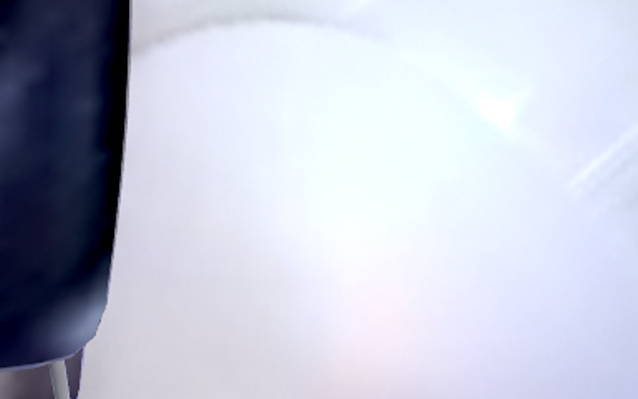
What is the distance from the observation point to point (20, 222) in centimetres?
15.9

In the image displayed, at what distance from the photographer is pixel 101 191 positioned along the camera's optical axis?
0.164 m

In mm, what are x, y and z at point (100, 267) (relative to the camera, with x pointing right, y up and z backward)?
(-30, -9, -164)

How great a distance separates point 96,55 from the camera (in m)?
0.163

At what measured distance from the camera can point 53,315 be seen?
0.528ft

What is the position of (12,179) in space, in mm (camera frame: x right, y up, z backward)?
(-40, 3, -158)

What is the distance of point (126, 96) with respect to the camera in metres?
0.166

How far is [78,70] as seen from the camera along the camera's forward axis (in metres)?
0.162

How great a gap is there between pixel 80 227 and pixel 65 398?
50 mm

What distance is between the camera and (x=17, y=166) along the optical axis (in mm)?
159

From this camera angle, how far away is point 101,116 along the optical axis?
163 mm

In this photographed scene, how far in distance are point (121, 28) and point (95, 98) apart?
0.010 m

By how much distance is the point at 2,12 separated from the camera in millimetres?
157

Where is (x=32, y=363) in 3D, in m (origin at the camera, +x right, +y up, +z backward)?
(-0.038, -0.022, -0.161)
